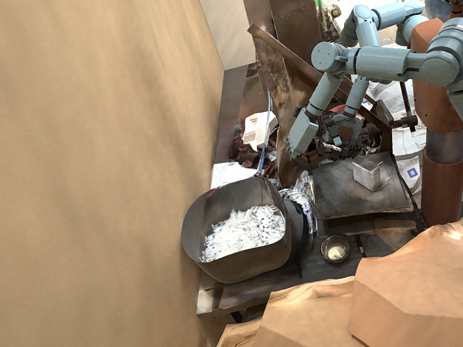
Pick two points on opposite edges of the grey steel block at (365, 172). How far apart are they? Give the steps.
Actual span ≈ 10.1 cm
Opposite edges: (353, 169), (380, 177)
Apparent span = √((380 - 353)² + (177 - 169)²) = 28 px
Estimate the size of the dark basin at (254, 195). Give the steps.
Actual span ≈ 37.0 cm
Opposite edges: (184, 248), (288, 213)
Apparent span = √((288 - 184)² + (248 - 213)²) = 110 px
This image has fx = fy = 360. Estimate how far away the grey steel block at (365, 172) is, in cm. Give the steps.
Distance = focal length × actual span / apparent span = 360 × 10.1 / 28 = 129.9 cm
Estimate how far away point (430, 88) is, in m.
1.084
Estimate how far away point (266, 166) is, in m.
1.607
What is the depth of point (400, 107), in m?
2.322
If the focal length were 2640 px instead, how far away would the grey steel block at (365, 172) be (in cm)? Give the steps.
Distance = focal length × actual span / apparent span = 2640 × 10.1 / 28 = 952.3 cm
